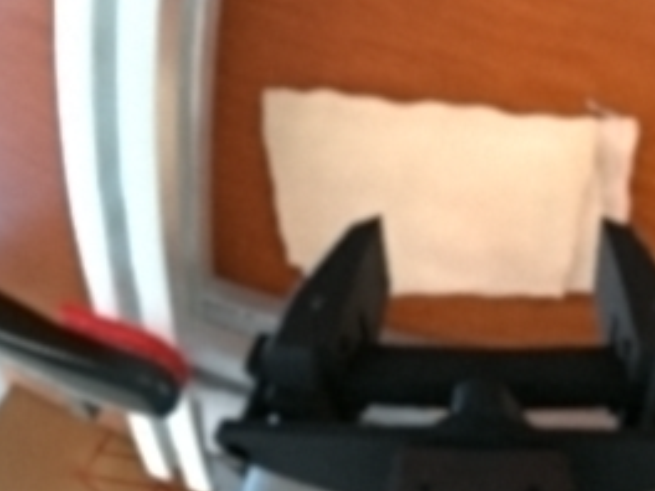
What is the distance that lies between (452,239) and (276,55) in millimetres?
84

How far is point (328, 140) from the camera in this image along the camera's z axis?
0.18 m

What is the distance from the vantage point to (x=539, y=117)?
155 millimetres

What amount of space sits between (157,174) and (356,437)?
0.10 meters

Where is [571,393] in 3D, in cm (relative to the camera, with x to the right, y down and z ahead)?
(4.5, 3.1, 10.0)

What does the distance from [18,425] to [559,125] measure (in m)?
0.40

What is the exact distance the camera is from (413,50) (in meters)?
0.16

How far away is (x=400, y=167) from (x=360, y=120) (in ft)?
0.07

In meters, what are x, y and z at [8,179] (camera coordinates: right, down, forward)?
(-0.161, -0.021, 0.250)

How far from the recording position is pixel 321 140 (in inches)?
7.00

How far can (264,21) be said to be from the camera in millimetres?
165

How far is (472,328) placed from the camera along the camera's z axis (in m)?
0.21

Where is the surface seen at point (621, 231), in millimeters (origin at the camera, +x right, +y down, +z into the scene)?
(69, -1, 118)

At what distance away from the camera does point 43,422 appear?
1.173ft

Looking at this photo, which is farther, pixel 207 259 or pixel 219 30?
pixel 207 259

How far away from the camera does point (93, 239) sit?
19.0cm

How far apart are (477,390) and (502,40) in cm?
10.6

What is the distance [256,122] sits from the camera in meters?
0.19

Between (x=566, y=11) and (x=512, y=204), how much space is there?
0.213 ft

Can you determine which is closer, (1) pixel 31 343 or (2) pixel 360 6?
(2) pixel 360 6
